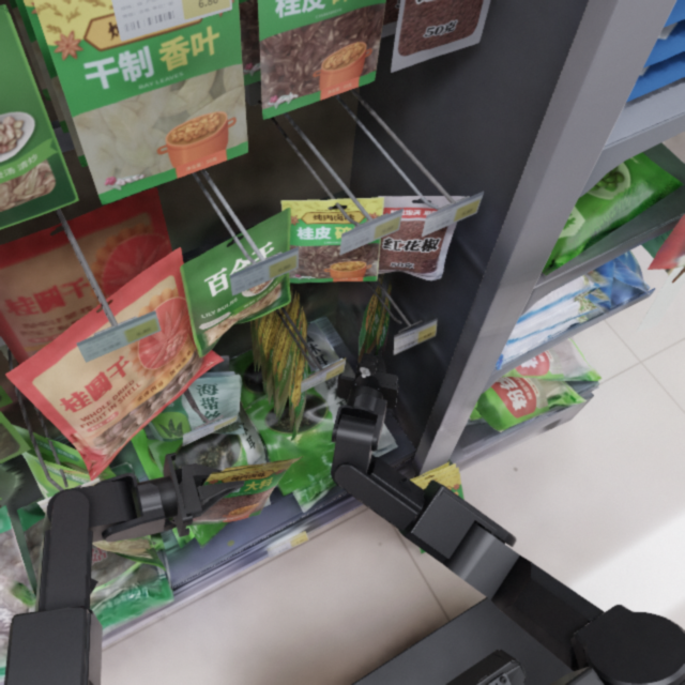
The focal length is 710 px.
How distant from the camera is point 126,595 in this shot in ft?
4.180

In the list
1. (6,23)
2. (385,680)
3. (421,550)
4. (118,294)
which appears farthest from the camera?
(421,550)

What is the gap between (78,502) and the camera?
2.949ft

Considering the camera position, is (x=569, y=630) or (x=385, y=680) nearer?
(x=569, y=630)

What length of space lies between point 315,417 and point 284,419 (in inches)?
2.44

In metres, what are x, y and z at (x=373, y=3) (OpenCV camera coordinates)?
(0.029, -0.322, 0.672)

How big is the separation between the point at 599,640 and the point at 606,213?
573mm

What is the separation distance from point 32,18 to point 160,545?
1.002 m

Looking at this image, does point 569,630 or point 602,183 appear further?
point 602,183

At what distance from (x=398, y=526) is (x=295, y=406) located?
0.256 metres

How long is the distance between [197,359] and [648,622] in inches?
26.94

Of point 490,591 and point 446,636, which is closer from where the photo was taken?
point 490,591

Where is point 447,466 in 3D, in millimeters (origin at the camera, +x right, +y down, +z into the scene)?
(224, 263, 1504)

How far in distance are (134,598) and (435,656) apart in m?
0.547

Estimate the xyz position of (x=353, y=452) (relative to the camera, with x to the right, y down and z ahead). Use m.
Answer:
(0.018, 0.176, 1.132)

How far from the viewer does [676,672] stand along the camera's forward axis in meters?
0.781

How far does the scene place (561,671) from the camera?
1.235 meters

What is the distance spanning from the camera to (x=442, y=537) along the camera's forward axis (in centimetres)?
113.4

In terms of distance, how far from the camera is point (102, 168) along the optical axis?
2.164 ft

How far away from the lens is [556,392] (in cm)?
152.7

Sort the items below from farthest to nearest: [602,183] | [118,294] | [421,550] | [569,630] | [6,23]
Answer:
[421,550]
[602,183]
[569,630]
[118,294]
[6,23]

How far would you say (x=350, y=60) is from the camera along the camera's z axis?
2.326ft

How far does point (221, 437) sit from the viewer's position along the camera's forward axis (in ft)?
4.425
